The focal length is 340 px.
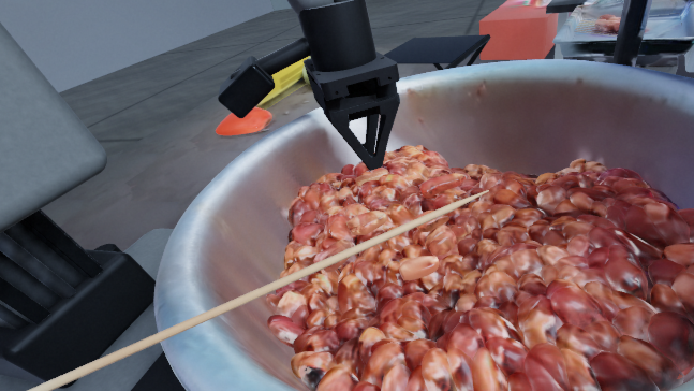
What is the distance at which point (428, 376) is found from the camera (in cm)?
17.7

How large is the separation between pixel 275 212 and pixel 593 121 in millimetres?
367

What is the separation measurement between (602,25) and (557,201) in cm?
104.0

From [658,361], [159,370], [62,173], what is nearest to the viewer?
[658,361]

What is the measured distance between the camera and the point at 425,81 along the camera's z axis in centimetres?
45.2

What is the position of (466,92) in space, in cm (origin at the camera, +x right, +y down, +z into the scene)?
(16.3, -13.3, 44.1)

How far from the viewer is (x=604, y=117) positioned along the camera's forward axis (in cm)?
33.4

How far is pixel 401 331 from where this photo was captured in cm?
22.7

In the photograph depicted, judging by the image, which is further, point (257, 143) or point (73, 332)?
point (73, 332)

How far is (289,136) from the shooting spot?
0.412 metres

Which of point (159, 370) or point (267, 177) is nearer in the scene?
point (267, 177)

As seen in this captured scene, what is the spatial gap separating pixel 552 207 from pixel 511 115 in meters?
0.197

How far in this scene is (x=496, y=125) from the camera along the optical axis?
441 mm

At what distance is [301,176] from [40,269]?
0.309 metres

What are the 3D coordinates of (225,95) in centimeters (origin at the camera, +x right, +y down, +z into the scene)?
(-8.6, -7.5, 30.5)

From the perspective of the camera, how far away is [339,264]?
0.302 m

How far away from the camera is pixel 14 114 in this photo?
13.96 inches
